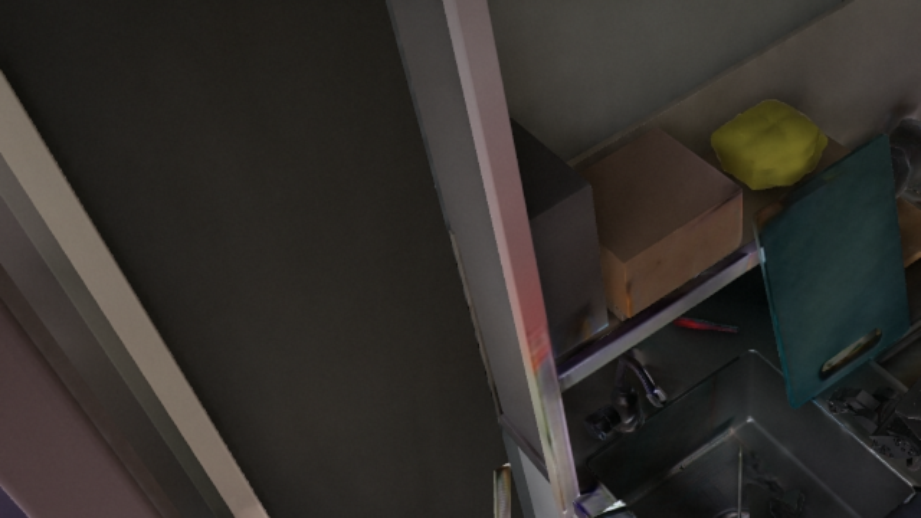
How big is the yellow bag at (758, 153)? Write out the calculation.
Real size ≈ 13.6 cm
Opposite edges: (730, 173), (809, 118)
Size in pixels = √((809 - 730)² + (173 - 118)²) = 96 px
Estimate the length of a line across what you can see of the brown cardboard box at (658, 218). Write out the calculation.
Real size ≈ 20.3 cm
Opposite edges: (616, 151), (694, 275)
Size in pixels = √((694 - 616)² + (275 - 151)²) = 146 px
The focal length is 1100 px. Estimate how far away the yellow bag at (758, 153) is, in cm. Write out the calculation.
Depth = focal length × real size / size in pixels = 1100 × 13.6 / 96 = 155.8 cm
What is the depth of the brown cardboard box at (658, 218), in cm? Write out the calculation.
Depth = focal length × real size / size in pixels = 1100 × 20.3 / 146 = 152.9 cm
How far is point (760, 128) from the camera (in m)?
1.573
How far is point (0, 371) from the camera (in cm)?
26.5
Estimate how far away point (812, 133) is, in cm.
156.1
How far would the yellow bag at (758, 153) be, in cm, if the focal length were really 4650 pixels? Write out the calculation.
Depth = focal length × real size / size in pixels = 4650 × 13.6 / 96 = 658.8 cm
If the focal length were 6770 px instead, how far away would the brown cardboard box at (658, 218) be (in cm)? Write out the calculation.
Depth = focal length × real size / size in pixels = 6770 × 20.3 / 146 = 941.3 cm
